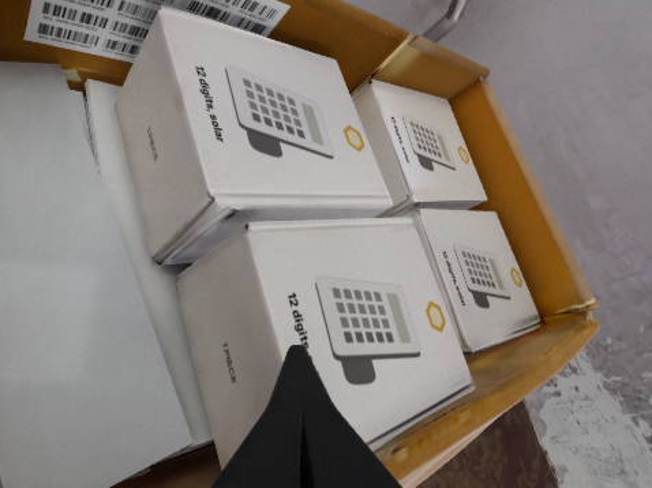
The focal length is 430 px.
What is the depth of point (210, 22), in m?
0.267
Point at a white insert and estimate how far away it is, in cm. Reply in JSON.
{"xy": [18, 201], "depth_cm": 24.2}
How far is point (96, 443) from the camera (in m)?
0.216
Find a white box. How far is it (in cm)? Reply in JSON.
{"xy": [255, 138], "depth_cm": 25.1}
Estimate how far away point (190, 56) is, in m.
0.244
